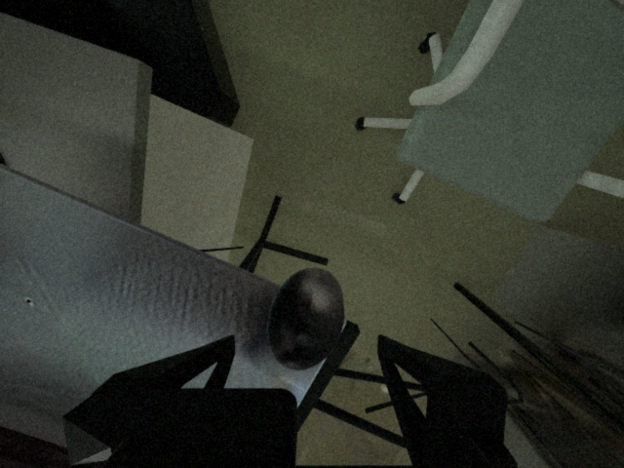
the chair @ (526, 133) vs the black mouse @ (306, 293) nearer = black mouse
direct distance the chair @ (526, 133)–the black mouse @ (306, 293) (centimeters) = 69.4
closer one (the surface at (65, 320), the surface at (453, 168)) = surface at (65, 320)
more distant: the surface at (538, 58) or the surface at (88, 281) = surface at (538, 58)
